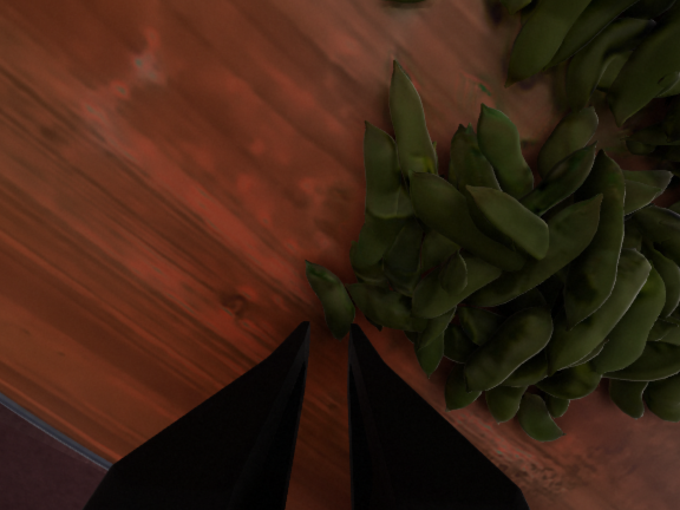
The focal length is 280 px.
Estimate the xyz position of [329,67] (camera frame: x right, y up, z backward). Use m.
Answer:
(-0.004, 0.067, -0.100)

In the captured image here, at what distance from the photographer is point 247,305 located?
0.396 feet

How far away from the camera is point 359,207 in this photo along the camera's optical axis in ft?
0.365

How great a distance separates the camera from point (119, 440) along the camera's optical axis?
0.137 meters

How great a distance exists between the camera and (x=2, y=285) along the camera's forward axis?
11.9 centimetres

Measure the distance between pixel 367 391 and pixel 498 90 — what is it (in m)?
0.110

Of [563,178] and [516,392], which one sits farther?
[516,392]

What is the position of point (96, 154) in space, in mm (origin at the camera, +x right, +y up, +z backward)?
(-94, 39, -107)

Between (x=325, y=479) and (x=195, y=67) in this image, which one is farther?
(x=325, y=479)

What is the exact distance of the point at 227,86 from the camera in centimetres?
10.2

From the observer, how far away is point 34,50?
0.099 metres

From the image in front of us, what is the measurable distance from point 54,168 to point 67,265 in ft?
0.128

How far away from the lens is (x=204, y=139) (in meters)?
0.106

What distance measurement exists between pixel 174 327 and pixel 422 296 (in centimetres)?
10.6

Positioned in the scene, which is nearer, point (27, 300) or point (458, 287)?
point (458, 287)

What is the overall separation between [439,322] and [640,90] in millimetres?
96

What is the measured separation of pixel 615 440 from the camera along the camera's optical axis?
0.445 ft
